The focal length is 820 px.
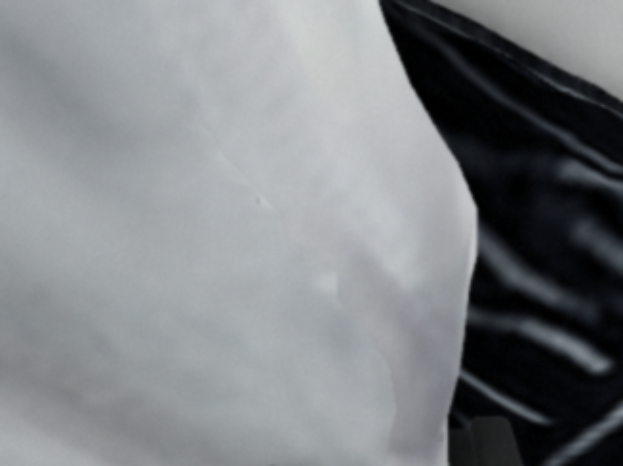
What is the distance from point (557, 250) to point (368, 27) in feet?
0.243

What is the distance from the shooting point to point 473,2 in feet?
0.394

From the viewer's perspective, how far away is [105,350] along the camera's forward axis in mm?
72

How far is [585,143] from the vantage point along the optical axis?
0.395 feet

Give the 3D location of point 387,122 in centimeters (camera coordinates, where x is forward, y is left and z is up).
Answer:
(6.9, -0.7, 0.9)

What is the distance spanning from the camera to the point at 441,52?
0.384ft

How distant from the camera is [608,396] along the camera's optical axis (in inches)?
5.76

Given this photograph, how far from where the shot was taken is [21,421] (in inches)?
3.63

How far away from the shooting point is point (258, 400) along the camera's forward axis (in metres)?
0.073

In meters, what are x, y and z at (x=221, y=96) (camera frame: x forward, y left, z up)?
(0.052, 0.006, 0.009)

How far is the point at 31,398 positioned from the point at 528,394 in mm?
95

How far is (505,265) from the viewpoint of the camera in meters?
0.133

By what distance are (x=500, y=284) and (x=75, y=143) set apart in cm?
9.5

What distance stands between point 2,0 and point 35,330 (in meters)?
0.033

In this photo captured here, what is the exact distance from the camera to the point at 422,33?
116mm

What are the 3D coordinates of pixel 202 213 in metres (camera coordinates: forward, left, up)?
(0.059, 0.008, 0.001)
